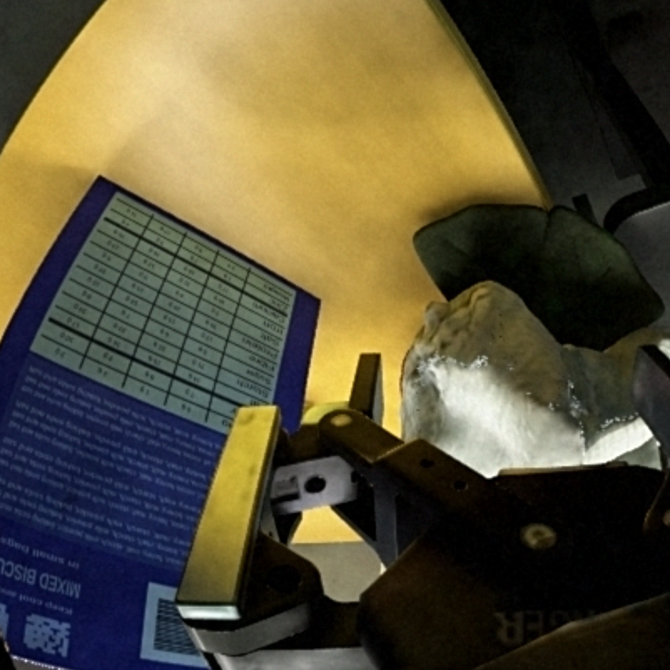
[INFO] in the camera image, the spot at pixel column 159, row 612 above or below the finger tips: below
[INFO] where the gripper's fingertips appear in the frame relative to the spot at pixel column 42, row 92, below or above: below
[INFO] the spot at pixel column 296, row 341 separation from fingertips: 149 mm
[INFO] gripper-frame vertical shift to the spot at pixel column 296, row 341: 40 mm down
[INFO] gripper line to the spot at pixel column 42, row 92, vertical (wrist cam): 113 mm up
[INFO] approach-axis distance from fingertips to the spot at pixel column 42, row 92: 47 mm
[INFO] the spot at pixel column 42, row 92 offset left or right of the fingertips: 214 mm to the left
